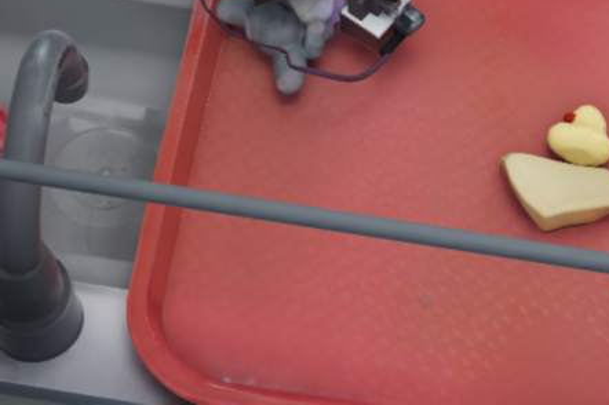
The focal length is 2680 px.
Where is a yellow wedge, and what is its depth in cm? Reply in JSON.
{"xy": [576, 185], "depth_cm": 136.0}
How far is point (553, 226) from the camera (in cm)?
136.6
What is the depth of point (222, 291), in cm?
135.6
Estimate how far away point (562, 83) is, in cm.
141.9
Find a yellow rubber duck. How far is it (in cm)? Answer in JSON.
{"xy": [583, 137], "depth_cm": 137.4}
